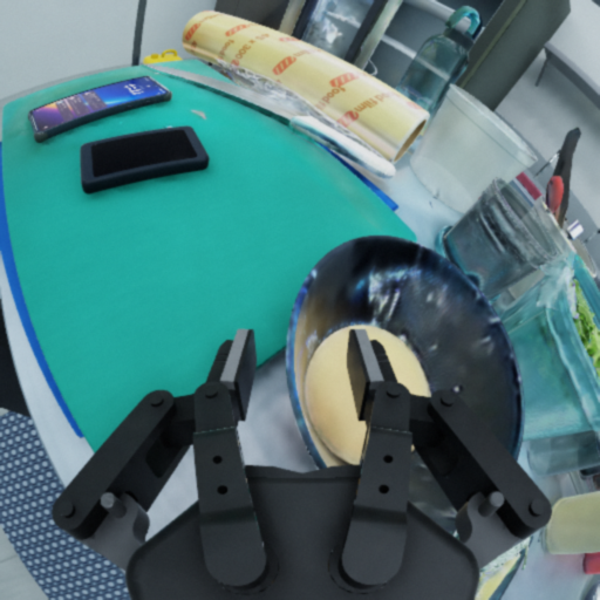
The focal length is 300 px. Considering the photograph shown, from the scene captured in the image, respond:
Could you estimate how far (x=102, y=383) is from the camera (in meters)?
0.131

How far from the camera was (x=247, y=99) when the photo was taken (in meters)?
0.316

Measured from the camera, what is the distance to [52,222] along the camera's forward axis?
0.159 m

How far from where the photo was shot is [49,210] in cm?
16.2

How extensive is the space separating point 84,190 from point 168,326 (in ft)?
0.439

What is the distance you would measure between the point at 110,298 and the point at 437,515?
21.7 centimetres

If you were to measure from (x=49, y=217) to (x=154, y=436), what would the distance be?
0.194 metres

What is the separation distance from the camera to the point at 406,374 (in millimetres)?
208

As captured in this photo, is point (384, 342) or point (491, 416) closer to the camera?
point (491, 416)

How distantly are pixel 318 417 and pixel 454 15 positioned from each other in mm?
623

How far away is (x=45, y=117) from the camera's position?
0.618 ft

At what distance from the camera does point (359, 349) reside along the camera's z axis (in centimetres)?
11.6

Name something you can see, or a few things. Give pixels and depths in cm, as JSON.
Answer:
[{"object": "chef knife", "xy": [302, 118], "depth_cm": 30.6}, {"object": "translucent plastic tub", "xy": [470, 134], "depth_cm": 30.6}, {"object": "smartphone", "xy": [82, 106], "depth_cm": 21.3}]

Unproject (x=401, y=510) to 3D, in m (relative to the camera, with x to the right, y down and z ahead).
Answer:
(0.022, 0.047, 0.052)

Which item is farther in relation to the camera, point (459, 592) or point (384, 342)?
point (384, 342)

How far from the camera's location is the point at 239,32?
1.086 ft

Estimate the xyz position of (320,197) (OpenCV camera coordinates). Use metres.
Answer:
(0.019, -0.096, 0.265)

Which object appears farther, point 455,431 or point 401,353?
point 401,353
